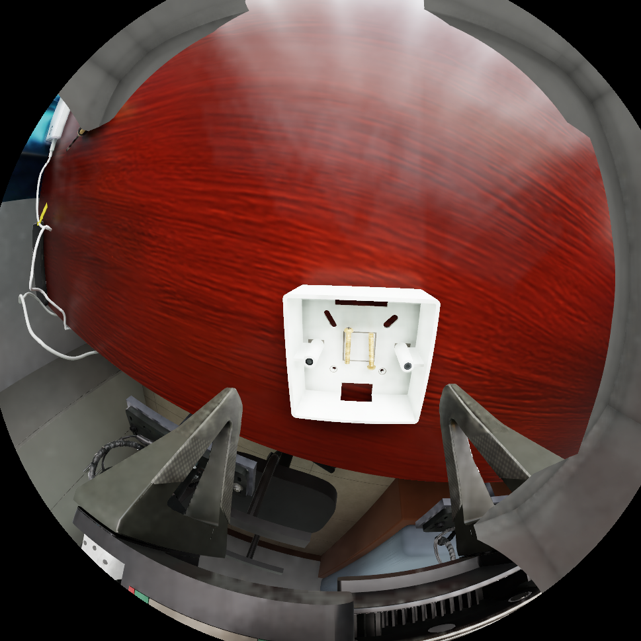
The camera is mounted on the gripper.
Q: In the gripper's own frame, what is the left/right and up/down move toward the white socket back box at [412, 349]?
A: 52 millimeters to the right, then 26 millimeters down
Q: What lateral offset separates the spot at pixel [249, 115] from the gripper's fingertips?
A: 68 millimeters to the left
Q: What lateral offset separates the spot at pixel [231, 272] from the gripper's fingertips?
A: 81 millimeters to the left
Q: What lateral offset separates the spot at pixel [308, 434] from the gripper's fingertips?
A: 28 millimeters to the left
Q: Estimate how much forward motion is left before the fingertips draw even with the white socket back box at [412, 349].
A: ~61 millimeters
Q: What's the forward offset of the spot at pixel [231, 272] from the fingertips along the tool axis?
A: ~94 millimeters
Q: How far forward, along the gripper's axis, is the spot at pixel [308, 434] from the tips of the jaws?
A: ~48 millimeters
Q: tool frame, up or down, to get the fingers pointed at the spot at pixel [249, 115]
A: up
